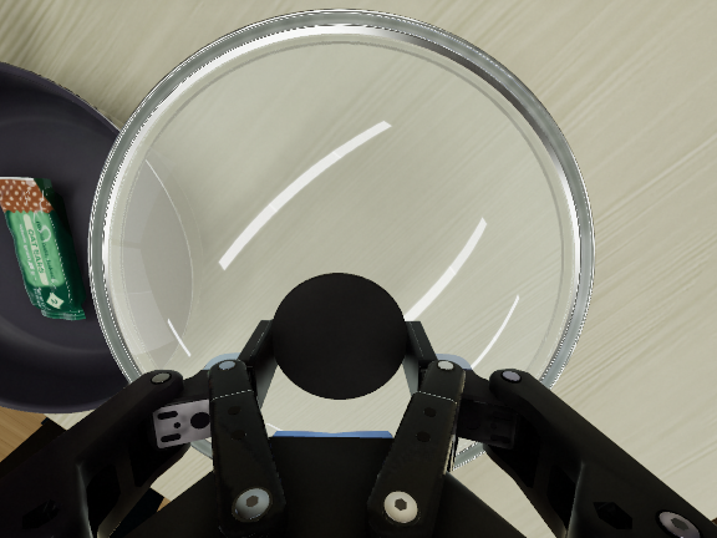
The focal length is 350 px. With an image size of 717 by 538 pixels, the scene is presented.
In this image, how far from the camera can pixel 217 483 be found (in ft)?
0.215

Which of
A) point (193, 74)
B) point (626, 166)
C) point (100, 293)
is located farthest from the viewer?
point (626, 166)

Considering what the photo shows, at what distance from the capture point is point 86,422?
8.6 centimetres

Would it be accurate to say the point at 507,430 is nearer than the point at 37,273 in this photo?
Yes

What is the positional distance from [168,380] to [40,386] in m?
0.329

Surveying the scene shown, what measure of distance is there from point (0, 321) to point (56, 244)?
0.410ft

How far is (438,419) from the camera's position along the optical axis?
8.4 centimetres

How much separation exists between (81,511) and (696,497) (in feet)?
2.013

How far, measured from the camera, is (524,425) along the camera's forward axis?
0.353 feet

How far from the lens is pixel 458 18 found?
276 millimetres

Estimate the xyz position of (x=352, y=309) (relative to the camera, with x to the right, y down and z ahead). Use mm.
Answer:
(-3, 16, 143)

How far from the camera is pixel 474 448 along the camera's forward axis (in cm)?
23.0

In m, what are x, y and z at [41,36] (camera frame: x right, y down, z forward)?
(-0.250, -0.183, 0.270)

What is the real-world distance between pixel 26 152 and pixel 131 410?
32.8 cm

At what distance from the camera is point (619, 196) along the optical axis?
1.050ft

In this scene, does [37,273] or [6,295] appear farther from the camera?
[6,295]

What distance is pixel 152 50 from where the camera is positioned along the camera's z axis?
0.275 metres
